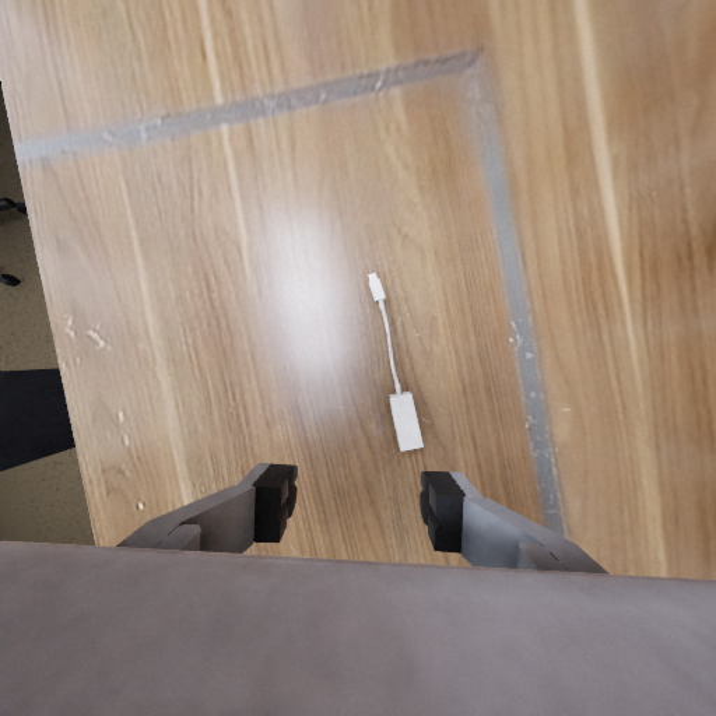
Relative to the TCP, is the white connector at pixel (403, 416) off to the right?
Yep.

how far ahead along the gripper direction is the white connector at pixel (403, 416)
10.6 cm.

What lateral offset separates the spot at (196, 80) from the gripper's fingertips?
Left 15.7 cm.

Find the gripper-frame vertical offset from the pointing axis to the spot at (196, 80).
Up 31.5 cm.

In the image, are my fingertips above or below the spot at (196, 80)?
Below.

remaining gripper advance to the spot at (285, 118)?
11.8 cm.

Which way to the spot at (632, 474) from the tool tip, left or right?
Right.

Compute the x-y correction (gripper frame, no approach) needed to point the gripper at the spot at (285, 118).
Left 7.1 cm; up 27.7 cm.

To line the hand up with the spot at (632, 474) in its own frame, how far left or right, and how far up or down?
Right 26.0 cm; down 6.2 cm.

